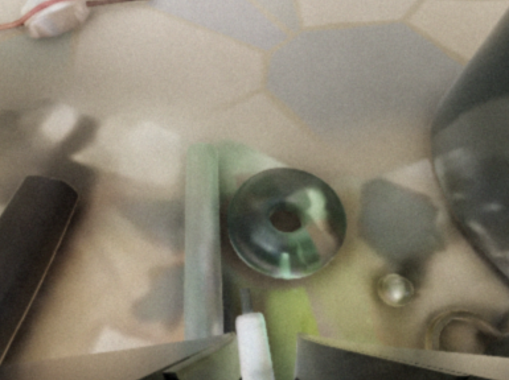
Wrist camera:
the long metal bar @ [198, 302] relative to gripper	20mm left / 9mm up / 18mm forward.
Image up/down needed from the gripper's centerline for the dark round disc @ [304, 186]	Up.
left or right from the jaws to the acorn nut @ [403, 293]	Right.
forward fingertip travel left to the metal ring @ [434, 327]	22mm.
the metal ring @ [434, 327] L/R of the jaws	Right.
tool-frame up/down offset to the acorn nut @ [403, 293]	10mm up.
the surface at [290, 180] approach depth from fingertips	39mm.
required lateral move for the dark round disc	Right.
